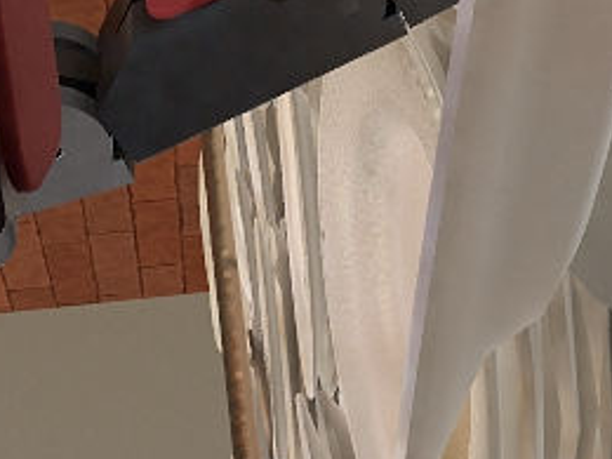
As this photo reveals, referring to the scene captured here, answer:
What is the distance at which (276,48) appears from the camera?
1.002 feet

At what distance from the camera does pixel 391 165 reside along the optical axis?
18.07 inches

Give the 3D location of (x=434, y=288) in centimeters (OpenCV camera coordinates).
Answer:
(1.6, 0.7, 13.4)

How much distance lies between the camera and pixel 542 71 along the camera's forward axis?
152 mm

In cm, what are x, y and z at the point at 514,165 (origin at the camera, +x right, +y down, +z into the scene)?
(2.9, -0.9, 15.2)

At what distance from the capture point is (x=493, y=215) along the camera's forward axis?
5.86 inches

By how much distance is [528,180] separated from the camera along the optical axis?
0.535 feet

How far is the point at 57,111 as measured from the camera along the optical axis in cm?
16.3

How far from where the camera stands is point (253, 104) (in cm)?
31.8

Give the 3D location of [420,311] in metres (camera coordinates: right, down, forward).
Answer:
(0.014, 0.010, 0.137)

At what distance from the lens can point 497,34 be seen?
0.404 feet

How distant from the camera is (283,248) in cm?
90.7

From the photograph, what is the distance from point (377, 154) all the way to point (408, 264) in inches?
1.89
